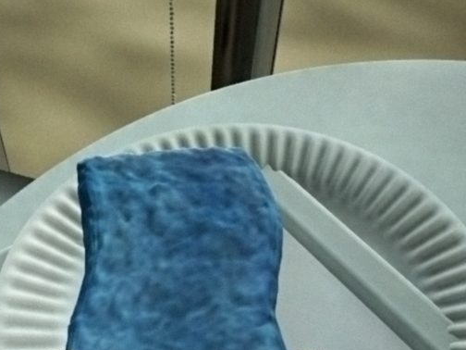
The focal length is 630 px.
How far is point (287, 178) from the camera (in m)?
0.32
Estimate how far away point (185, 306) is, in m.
0.18
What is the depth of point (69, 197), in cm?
31.0
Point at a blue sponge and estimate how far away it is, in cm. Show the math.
Position in the image: (203, 270)
Opposite edges: (67, 331), (275, 314)
Apparent size = sqrt((275 - 67)**2 + (331 - 314)**2) = 209 px
Actual size ~ 5.8 cm
Depth = focal length * actual size / apparent size = 630 * 5.8 / 209 = 17.5 cm
